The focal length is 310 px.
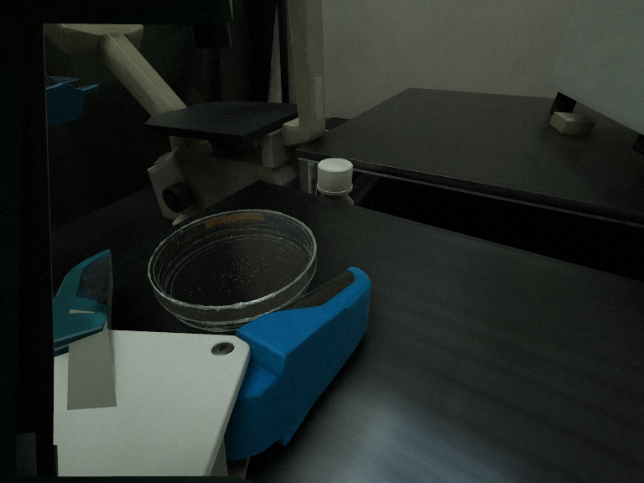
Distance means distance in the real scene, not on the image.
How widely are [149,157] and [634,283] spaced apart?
1.494m

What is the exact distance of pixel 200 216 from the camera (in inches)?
10.64

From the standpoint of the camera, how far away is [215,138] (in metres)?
0.359

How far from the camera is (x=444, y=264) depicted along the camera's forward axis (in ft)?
0.703

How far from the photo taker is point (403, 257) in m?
0.221

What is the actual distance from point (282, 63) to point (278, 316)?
1184 millimetres

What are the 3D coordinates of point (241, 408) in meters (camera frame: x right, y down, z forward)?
(-0.025, 0.052, 0.095)

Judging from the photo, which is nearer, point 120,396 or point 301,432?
point 120,396

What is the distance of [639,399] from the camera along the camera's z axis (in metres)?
0.136

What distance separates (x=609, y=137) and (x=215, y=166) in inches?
21.01

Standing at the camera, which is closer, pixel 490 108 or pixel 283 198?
pixel 283 198

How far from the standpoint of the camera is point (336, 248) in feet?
0.755

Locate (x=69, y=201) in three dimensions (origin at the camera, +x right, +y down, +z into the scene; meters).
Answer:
(-0.958, -0.151, 1.164)

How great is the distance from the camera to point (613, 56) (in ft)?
1.095

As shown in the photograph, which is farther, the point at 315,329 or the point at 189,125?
the point at 189,125

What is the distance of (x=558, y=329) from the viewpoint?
0.168m

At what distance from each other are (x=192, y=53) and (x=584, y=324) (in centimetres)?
140.0

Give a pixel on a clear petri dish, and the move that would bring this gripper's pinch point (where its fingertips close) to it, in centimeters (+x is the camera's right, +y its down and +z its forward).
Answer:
[245,268], offset (0.9, -0.3, -2.0)
